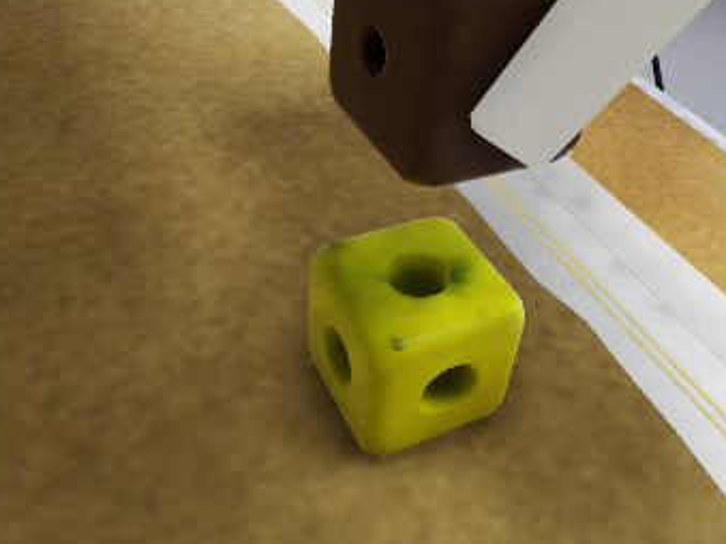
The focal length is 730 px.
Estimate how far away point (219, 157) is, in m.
0.247
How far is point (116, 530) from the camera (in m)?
0.145
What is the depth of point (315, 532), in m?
0.149
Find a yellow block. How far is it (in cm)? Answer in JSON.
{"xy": [446, 307], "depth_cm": 15.0}
